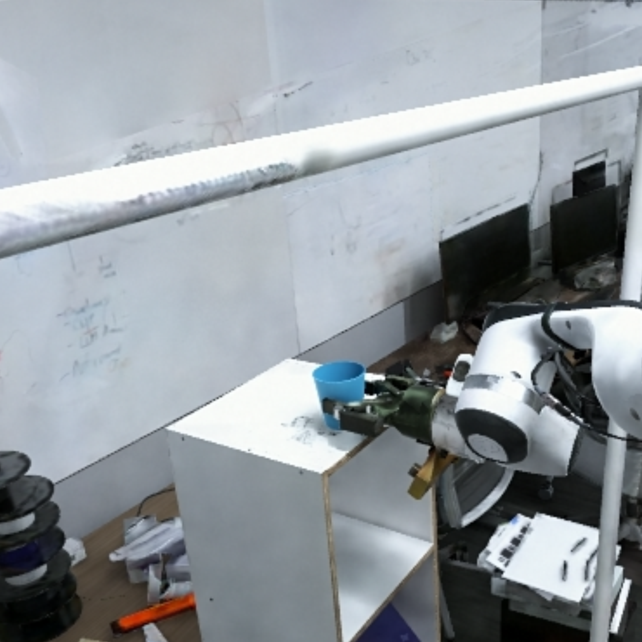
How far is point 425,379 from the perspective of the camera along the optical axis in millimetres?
2897

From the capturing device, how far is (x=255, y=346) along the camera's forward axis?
8.356 ft

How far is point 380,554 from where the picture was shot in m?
1.284

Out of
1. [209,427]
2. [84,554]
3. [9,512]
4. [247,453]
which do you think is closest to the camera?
[247,453]

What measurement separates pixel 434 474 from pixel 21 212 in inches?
29.16

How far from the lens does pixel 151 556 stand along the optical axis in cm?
185.0

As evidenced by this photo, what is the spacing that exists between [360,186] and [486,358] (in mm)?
2101

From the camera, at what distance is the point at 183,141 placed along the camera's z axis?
217.8 cm

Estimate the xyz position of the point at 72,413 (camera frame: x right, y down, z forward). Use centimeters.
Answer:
(-66.7, 24.9, 200.1)

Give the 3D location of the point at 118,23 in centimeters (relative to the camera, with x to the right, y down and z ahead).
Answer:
(-52.3, -76.9, 195.8)

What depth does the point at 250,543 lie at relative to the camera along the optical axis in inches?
43.78

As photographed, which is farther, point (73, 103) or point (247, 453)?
point (73, 103)

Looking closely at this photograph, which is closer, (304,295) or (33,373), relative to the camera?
(33,373)

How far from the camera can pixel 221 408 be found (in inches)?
47.16

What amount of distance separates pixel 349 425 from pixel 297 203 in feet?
5.583

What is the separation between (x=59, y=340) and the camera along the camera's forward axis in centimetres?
194.3

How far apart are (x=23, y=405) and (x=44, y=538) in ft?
1.154
